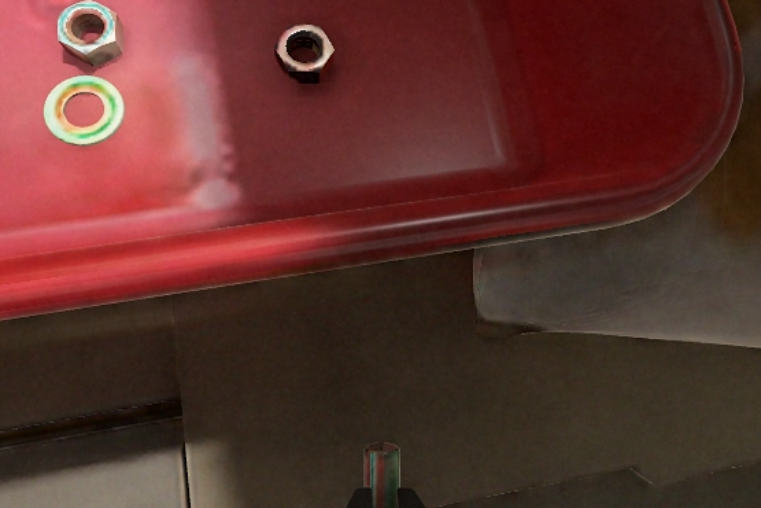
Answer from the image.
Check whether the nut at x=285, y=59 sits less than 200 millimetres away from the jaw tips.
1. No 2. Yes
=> 2. Yes
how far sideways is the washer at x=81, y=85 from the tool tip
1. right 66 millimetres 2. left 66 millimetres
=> 2. left 66 millimetres
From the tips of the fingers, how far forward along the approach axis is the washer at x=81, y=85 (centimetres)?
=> 1.6 centimetres
